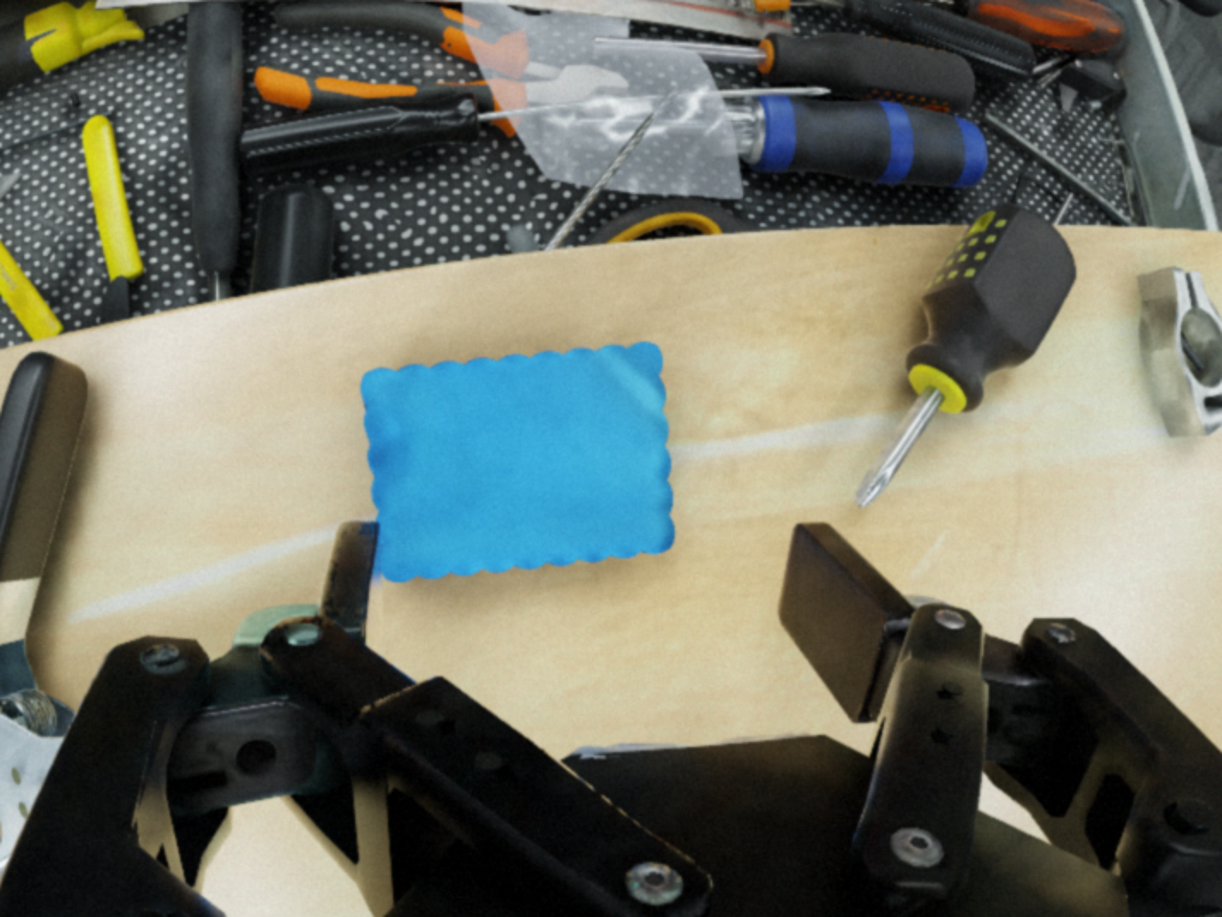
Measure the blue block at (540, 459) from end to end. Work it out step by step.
True size ≈ 6.1 cm
Edges: (374, 476), (665, 447)
Apparent size = √((665 − 374)² + (476 − 447)²) = 292 px
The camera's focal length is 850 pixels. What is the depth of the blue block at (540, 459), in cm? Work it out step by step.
Depth = focal length × true size ÷ apparent size = 850 × 6.1 ÷ 292 = 17.8 cm
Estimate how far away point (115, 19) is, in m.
0.29
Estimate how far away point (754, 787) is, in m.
0.09
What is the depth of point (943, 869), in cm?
6.6
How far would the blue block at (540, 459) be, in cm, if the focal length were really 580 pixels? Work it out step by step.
Depth = focal length × true size ÷ apparent size = 580 × 6.1 ÷ 292 = 12.1 cm
